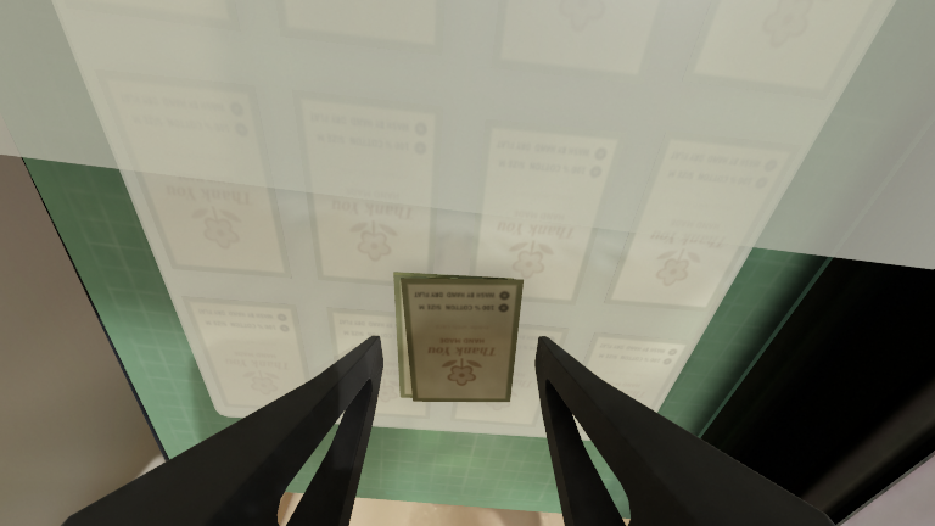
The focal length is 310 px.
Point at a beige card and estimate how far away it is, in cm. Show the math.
Pixel: (446, 314)
Edges: (406, 339), (517, 340)
Span in the image = sqrt((517 - 406)^2 + (340 - 339)^2) = 111 px
Physical span ≈ 4.4 cm
Depth = focal length * physical span / span in the image = 310 * 4.4 / 111 = 12.3 cm
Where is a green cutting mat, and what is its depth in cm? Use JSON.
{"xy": [90, 240], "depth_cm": 11.5}
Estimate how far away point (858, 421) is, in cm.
10.6
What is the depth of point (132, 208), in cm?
11.0
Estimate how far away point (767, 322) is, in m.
0.13
